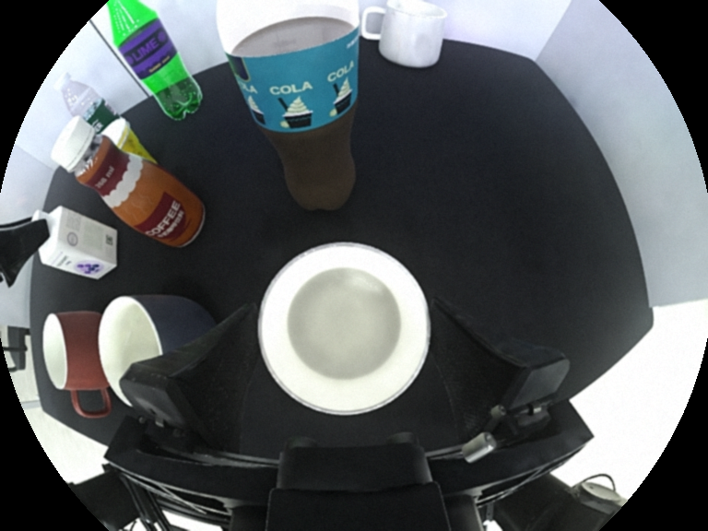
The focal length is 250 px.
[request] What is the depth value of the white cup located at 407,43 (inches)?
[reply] 9.2 inches
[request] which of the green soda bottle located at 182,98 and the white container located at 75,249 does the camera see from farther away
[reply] The green soda bottle
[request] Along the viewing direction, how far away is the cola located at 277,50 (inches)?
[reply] 2.4 inches
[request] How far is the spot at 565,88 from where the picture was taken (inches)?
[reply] 11.1 inches
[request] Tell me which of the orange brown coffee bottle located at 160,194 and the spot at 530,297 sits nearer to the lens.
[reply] The orange brown coffee bottle located at 160,194
